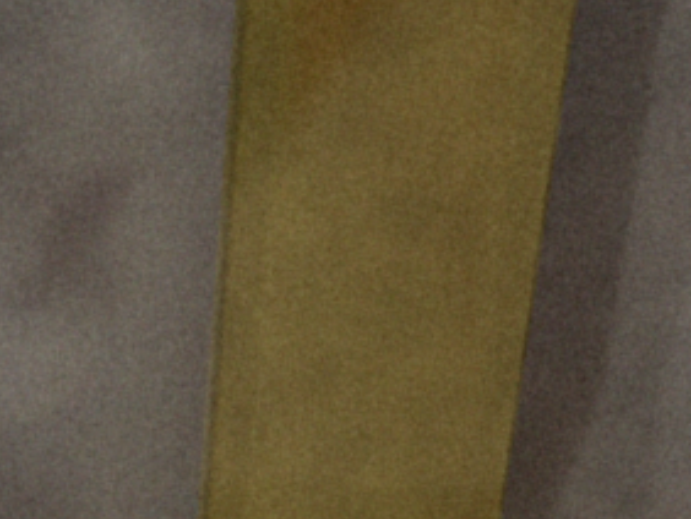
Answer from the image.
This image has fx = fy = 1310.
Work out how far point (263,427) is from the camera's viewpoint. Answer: 108 millimetres
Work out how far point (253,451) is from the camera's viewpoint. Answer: 109 millimetres
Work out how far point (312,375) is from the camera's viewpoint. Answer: 108 millimetres
